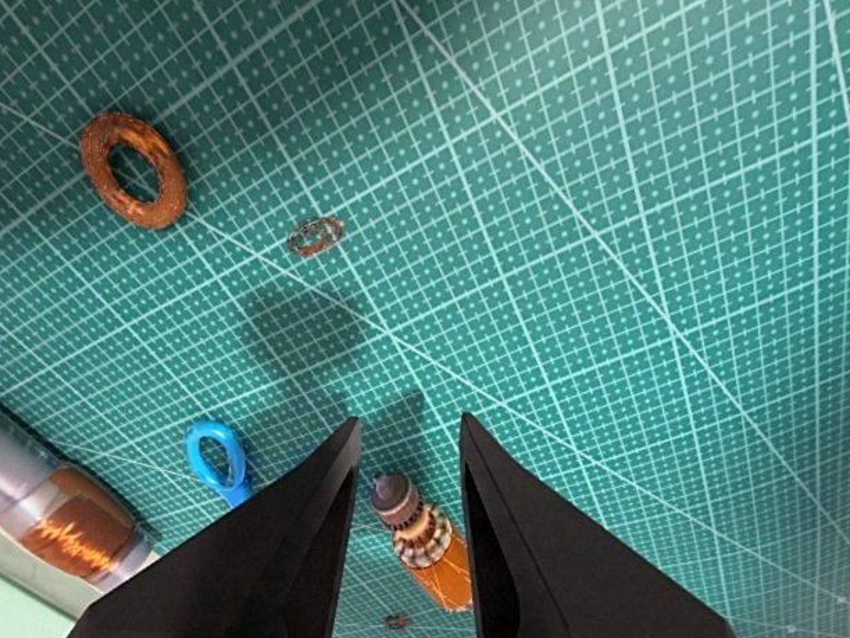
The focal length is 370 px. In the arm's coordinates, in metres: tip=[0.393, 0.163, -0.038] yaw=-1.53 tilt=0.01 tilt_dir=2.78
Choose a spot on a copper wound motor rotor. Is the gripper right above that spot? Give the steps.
Copper wound motor rotor: at (440, 549)
Where the gripper would land: (413, 350)
Error right in the image ~ 0.015 m
Error up in the image ~ -0.091 m
Image right, in the arm's axes = (cos(yaw), sin(yaw)) = (cos(-1.53), sin(-1.53)) = (0.041, -0.999)
Image up, in the arm's axes = (-sin(yaw), cos(yaw)) = (0.999, 0.041)
Move = error right * image right + error up * image up = 0.015 * (0.041, -0.999) + (-0.091) * (0.999, 0.041) = (-0.090, -0.019) m
Target = tip + move = (0.393, 0.163) + (-0.090, -0.019) = (0.303, 0.144) m
Length of the move = sqrt((-0.090)**2 + (-0.019)**2) = 0.092 m
Lined up (within 0.02 m)? 0.092 >= 0.02, so no
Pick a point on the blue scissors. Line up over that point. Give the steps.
Blue scissors: at (232, 488)
Where the gripper would land: (413, 350)
Error right in the image ~ -0.093 m
Error up in the image ~ -0.083 m
Image right, in the arm's axes = (cos(yaw), sin(yaw)) = (cos(-1.53), sin(-1.53)) = (0.041, -0.999)
Image up, in the arm's axes = (-sin(yaw), cos(yaw)) = (0.999, 0.041)
Move = error right * image right + error up * image up = -0.093 * (0.041, -0.999) + (-0.083) * (0.999, 0.041) = (-0.087, 0.090) m
Target = tip + move = (0.393, 0.163) + (-0.087, 0.090) = (0.306, 0.253) m
Length of the move = sqrt((-0.087)**2 + 0.090**2) = 0.125 m
Lined up before moving (within 0.02 m)? 0.125 >= 0.02, so no
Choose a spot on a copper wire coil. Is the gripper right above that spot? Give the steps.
Copper wire coil: at (172, 193)
Where the gripper would land: (413, 350)
Error right in the image ~ -0.087 m
Error up in the image ~ 0.063 m
Image right, in the arm's axes = (cos(yaw), sin(yaw)) = (cos(-1.53), sin(-1.53)) = (0.041, -0.999)
Image up, in the arm's axes = (-sin(yaw), cos(yaw)) = (0.999, 0.041)
Move = error right * image right + error up * image up = -0.087 * (0.041, -0.999) + 0.063 * (0.999, 0.041) = (0.059, 0.089) m
Target = tip + move = (0.393, 0.163) + (0.059, 0.089) = (0.452, 0.252) m
Length of the move = sqrt(0.059**2 + 0.089**2) = 0.107 m
Lined up (within 0.02 m)? 0.107 >= 0.02, so no
